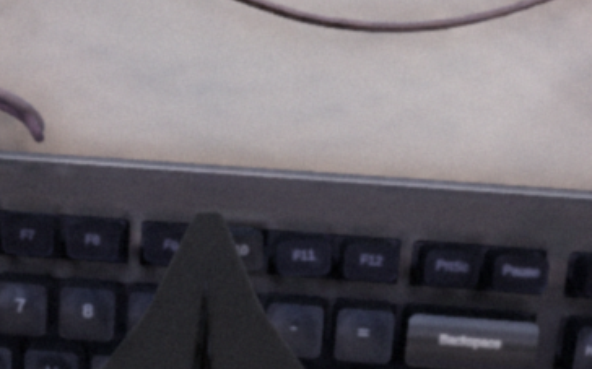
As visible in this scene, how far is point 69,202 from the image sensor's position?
11.5 centimetres

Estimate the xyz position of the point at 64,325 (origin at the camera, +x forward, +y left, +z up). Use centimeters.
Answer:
(11.6, 6.6, -3.9)

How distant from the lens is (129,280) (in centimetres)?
12.1

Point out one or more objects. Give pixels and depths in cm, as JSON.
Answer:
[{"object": "backspace keycap", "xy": [454, 337], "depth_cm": 13.4}, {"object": "print screen key", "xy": [461, 264], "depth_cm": 13.0}]

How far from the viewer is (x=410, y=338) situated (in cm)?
13.2

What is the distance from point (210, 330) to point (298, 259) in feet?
0.21

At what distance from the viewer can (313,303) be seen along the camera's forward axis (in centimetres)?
12.8

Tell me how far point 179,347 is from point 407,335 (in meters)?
0.09

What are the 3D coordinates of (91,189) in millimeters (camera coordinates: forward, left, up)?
(115, 58, -1)

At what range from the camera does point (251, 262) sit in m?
0.12

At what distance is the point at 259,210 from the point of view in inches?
4.87

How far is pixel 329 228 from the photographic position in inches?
5.02

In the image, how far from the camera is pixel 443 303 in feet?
0.45
